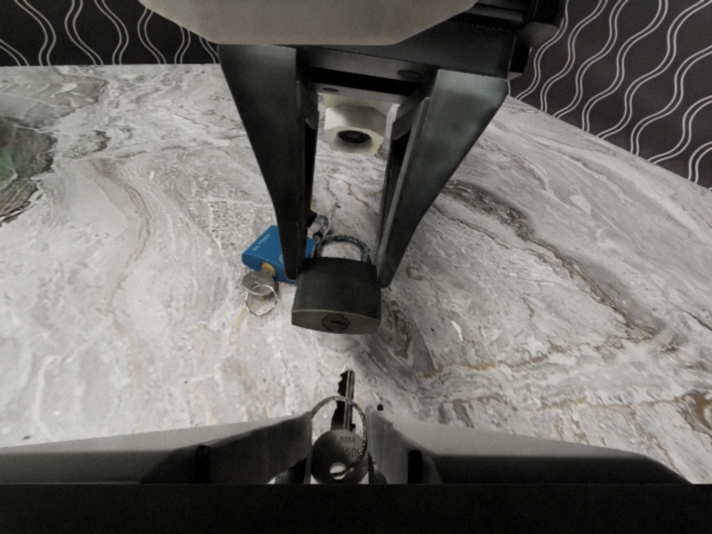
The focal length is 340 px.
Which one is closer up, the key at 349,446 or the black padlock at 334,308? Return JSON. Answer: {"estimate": "key"}
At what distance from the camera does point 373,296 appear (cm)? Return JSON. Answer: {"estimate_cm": 13}
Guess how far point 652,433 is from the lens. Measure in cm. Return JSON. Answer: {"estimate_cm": 18}
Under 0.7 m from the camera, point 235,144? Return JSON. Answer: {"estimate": true}
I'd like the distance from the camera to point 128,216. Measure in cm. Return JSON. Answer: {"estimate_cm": 24}
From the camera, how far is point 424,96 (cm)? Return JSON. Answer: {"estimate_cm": 10}
